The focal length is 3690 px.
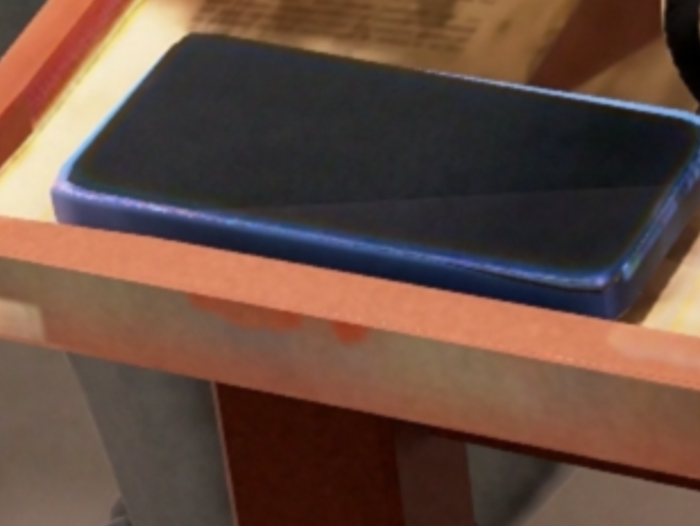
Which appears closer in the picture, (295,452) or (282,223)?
(282,223)

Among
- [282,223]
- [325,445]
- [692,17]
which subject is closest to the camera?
[692,17]

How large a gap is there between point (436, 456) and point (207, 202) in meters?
0.134

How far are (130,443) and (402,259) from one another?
0.405 metres

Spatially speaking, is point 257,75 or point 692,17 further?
point 257,75

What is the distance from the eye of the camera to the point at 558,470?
1504 millimetres

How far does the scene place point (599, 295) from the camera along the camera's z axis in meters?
0.788

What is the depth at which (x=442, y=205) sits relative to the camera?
2.675 ft

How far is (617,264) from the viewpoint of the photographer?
0.791 m

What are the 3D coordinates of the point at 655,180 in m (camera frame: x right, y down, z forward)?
(0.067, -0.018, 0.814)

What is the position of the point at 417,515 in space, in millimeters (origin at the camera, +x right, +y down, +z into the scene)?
(17, 63, 925)

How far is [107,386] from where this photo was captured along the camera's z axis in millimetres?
1189

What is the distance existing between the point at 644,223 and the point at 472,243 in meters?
0.038

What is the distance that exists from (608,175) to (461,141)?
3.7cm

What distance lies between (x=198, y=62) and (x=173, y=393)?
308 mm

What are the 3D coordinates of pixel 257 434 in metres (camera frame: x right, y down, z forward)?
(-0.023, 0.042, 0.912)

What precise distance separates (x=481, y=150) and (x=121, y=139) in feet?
0.277

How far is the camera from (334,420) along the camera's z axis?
899mm

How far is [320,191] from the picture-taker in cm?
82.4

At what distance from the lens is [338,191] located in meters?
0.824

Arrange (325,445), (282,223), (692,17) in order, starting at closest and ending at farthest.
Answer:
(692,17) → (282,223) → (325,445)

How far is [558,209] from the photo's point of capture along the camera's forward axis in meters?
0.809
